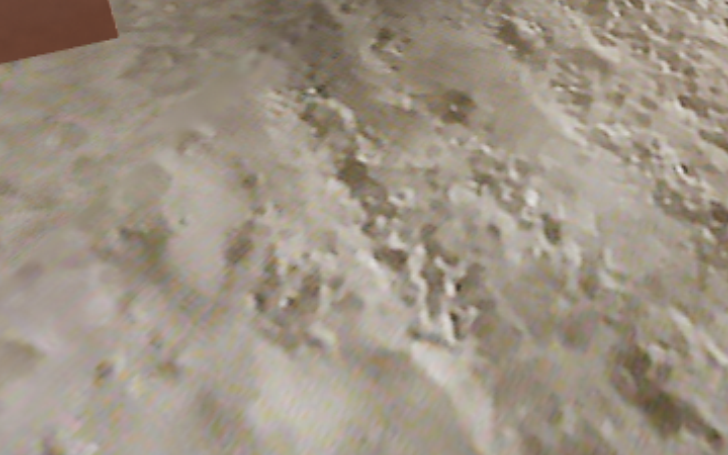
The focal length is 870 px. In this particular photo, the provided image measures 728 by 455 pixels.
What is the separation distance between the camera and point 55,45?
18.8 centimetres

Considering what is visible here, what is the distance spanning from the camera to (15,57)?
0.612 ft

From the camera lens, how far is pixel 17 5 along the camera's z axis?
178 millimetres

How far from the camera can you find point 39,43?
0.610 ft

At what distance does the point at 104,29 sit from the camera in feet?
0.619

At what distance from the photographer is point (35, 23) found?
18.2 centimetres

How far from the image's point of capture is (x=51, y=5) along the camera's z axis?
0.180 metres

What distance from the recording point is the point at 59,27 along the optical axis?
185mm

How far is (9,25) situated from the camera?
0.181 meters
